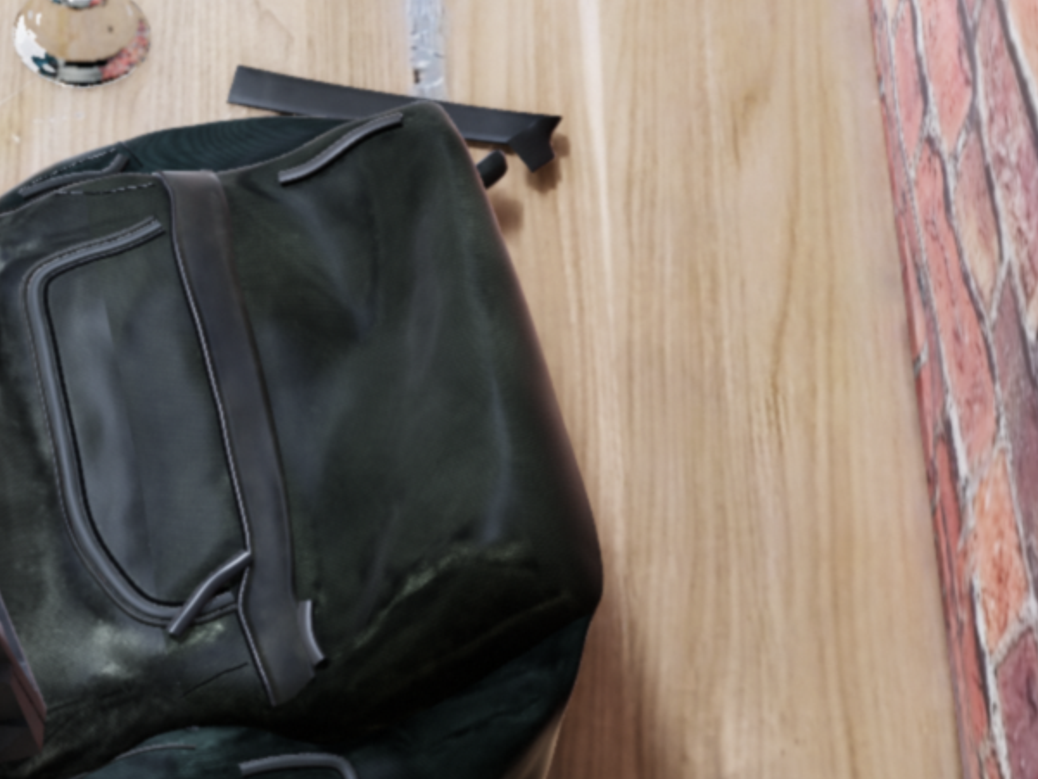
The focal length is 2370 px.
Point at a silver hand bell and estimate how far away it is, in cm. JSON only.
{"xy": [113, 23], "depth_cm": 130.9}
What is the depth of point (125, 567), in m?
1.046
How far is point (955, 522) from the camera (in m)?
1.250
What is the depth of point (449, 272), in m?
1.086
